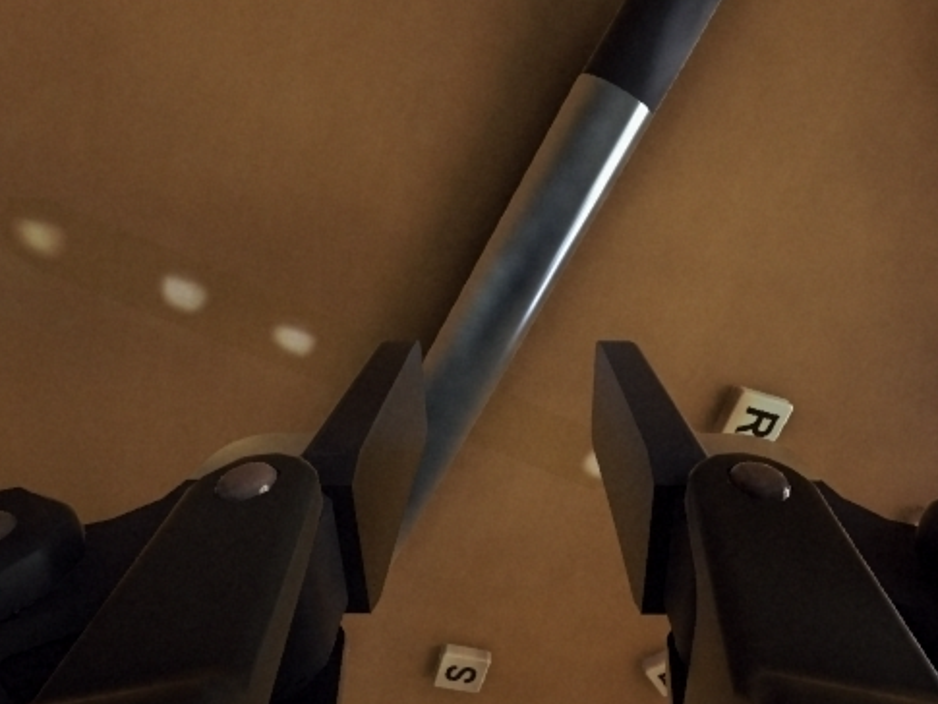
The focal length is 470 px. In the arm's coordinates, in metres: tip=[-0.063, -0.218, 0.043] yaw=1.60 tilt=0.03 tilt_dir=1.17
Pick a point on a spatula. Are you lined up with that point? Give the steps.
Spatula: pixel (629, 93)
Spot straight below the gripper: (507, 335)
Error right in the image ~ 0.026 m
Error up in the image ~ 0.054 m
Image right, in the arm's axes = (cos(yaw), sin(yaw)) = (cos(1.60), sin(1.60)) = (-0.029, 1.000)
Image up, in the arm's axes = (-sin(yaw), cos(yaw)) = (-1.000, -0.029)
Move = error right * image right + error up * image up = 0.026 * (-0.029, 1.000) + 0.054 * (-1.000, -0.029) = (-0.055, 0.024) m
New position = tip + move = (-0.063, -0.218) + (-0.055, 0.024) = (-0.118, -0.194) m
Length of the move = sqrt((-0.055)**2 + 0.024**2) = 0.060 m
Lined up (within 0.02 m)? 0.060 >= 0.02, so no
